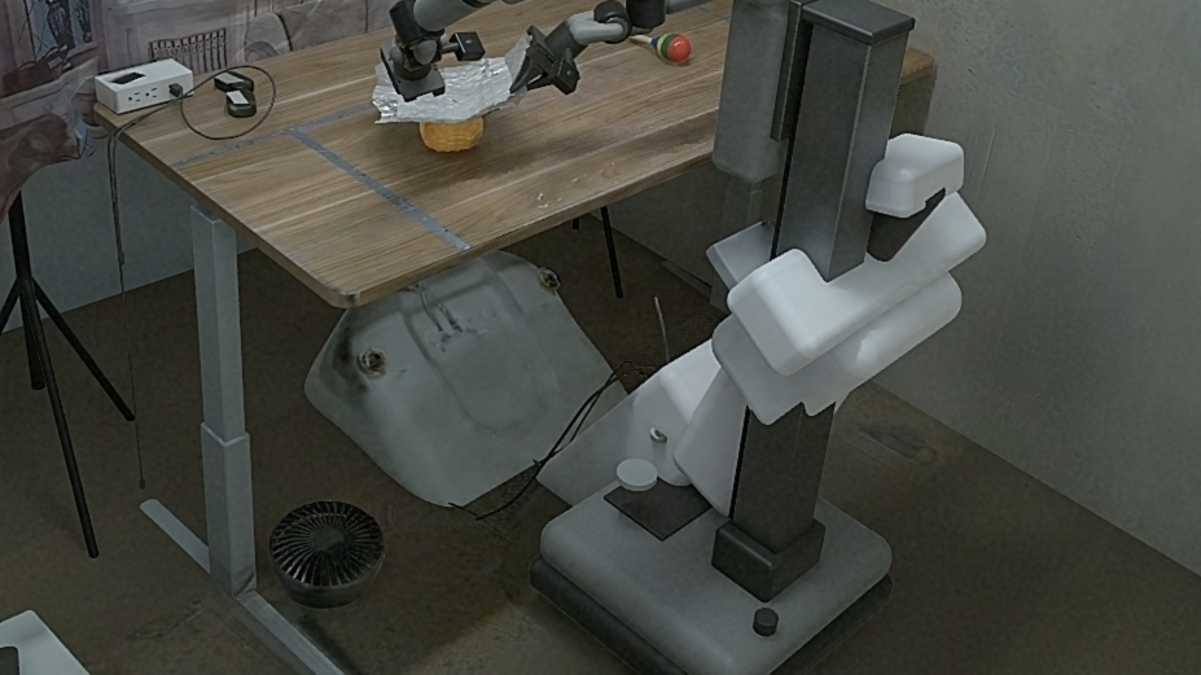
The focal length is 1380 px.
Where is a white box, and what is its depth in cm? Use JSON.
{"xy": [149, 87], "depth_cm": 230.1}
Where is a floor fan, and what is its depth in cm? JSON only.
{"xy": [331, 556], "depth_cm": 248.5}
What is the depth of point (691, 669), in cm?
225.0
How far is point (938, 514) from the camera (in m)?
2.884
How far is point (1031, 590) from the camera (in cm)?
271.7
